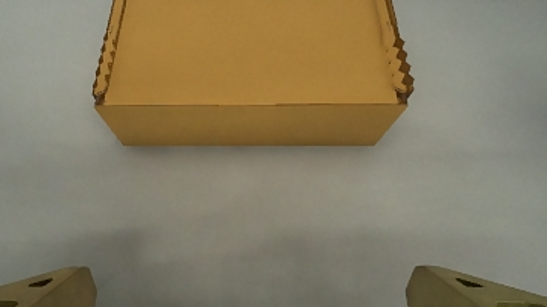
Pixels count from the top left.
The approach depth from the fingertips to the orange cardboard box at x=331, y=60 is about 0.097 metres.
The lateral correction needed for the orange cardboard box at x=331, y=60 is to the right.
